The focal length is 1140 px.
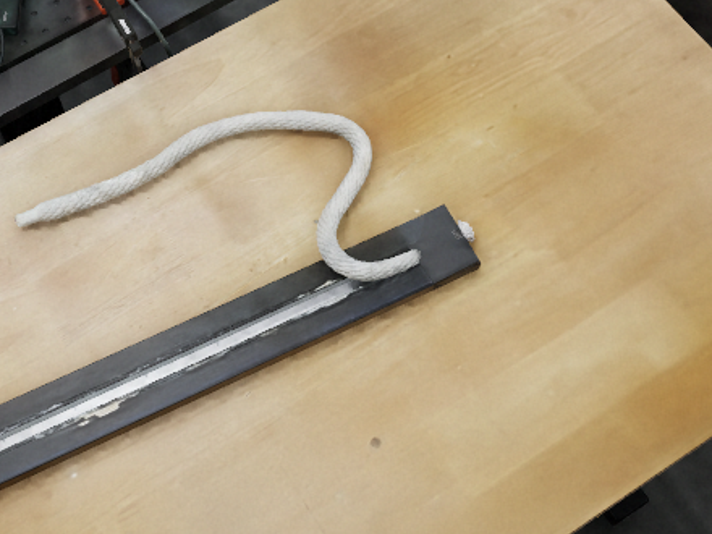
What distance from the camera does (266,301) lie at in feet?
3.390

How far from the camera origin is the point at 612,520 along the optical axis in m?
1.681

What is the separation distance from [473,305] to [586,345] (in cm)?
10.7

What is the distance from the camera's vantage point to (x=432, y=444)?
0.999 metres

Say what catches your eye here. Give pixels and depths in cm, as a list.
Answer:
- white flexible rope [356,182]: 108.4 cm
- black channel bar [2,458]: 96.5 cm

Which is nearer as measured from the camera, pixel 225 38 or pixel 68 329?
pixel 68 329

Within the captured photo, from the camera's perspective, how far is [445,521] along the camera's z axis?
0.972 meters

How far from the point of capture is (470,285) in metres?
1.062

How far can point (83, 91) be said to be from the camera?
199.5 centimetres

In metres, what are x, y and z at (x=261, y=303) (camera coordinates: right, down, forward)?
(-0.086, 0.033, 1.032)

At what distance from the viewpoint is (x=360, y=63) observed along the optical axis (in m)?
1.159

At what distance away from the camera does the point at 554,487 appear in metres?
0.986

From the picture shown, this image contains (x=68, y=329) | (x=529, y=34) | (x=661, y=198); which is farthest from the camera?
(x=529, y=34)

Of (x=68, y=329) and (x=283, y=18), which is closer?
(x=68, y=329)

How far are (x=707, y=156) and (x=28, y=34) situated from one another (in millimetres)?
684

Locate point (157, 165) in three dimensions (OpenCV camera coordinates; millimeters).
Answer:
(-190, -97, 1085)

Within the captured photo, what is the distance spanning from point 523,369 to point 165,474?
0.328 metres

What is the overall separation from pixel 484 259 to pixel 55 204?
405mm
